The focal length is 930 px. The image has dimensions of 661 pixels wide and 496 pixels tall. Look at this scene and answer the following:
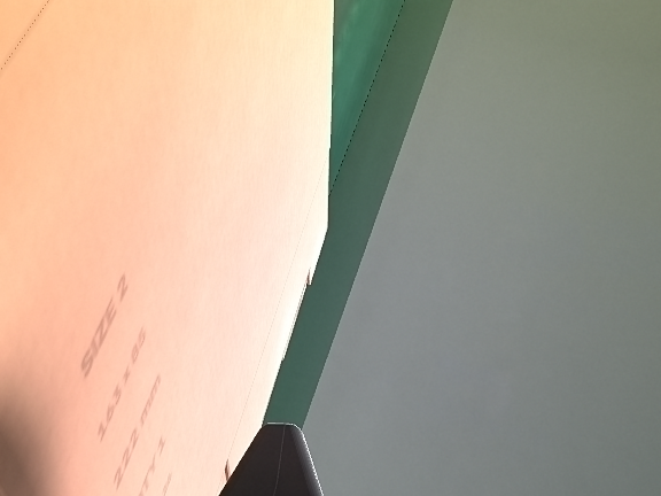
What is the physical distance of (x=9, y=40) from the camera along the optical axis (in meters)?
0.13

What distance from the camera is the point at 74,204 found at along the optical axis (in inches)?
6.20

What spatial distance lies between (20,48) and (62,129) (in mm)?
20

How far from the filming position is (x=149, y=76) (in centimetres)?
18.1

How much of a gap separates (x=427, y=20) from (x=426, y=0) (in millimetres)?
75

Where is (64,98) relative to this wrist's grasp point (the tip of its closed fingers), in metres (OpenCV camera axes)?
(-0.036, -0.050, 0.028)

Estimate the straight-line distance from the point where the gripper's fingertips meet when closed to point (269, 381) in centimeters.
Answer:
26.8

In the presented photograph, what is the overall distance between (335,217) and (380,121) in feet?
0.62

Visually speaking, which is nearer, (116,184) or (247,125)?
(116,184)

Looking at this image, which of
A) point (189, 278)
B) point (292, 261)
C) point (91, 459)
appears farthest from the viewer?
point (292, 261)

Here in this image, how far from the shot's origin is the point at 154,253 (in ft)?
0.67

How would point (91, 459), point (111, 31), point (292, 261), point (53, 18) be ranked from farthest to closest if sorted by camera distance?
point (292, 261), point (91, 459), point (111, 31), point (53, 18)

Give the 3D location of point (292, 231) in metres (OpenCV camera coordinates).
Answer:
(-0.015, -0.007, 0.370)

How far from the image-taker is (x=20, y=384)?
0.15 m

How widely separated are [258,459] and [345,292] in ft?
3.94

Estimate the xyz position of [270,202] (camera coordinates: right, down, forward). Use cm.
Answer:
(-2.1, -1.5, 31.7)

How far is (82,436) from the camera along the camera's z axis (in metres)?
0.18

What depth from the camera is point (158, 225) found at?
0.20 m

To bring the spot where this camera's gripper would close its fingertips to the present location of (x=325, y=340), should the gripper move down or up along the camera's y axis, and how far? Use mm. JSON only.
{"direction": "down", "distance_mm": 95}

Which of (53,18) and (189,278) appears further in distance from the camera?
(189,278)

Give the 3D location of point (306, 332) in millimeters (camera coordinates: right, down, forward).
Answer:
(-27, 96, 1060)

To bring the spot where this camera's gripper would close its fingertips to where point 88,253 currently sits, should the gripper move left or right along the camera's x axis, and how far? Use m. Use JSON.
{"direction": "left", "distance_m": 0.037}

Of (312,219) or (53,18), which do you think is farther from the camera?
(312,219)

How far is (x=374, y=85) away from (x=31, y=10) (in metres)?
0.92

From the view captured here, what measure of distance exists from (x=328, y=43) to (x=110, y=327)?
0.699ft

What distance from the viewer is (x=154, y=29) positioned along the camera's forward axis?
0.587ft

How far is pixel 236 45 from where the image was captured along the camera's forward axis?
239 millimetres
